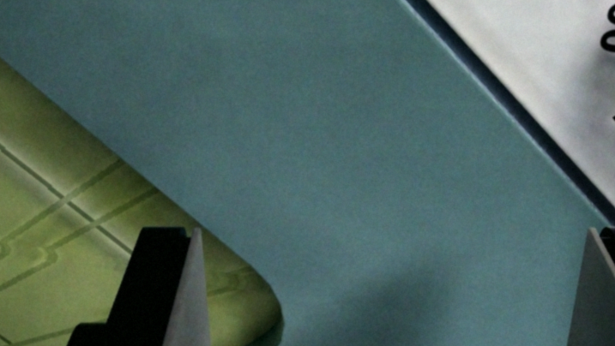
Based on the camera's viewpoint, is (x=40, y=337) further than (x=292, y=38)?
Yes

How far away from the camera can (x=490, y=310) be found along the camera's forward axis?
14.2 cm

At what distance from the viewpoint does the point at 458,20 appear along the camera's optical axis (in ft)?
0.363

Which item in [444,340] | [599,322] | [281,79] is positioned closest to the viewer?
[599,322]

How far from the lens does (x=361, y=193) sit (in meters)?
0.131

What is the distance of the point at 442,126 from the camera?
12.1cm

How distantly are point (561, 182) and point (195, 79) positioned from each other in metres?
0.059

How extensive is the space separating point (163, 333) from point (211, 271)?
7.2cm

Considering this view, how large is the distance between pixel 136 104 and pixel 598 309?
0.244 feet

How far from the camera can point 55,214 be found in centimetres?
15.6

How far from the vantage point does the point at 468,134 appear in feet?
0.398

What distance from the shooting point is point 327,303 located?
0.482ft

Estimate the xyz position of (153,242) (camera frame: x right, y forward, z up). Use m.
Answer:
(-0.019, 0.099, -0.009)

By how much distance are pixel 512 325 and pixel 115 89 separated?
3.16 inches

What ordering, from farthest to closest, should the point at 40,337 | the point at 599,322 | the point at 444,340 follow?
the point at 40,337, the point at 444,340, the point at 599,322

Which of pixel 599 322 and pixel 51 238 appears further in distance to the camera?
pixel 51 238

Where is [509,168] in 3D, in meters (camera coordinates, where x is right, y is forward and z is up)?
(0.031, 0.124, 0.001)

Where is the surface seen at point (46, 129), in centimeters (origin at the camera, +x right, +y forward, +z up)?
(-4.7, 14.4, 0.8)

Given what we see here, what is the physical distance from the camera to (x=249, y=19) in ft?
0.378

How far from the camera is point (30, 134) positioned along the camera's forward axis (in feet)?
0.475

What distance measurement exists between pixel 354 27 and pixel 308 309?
0.058 metres

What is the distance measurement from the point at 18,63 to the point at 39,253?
0.051 m
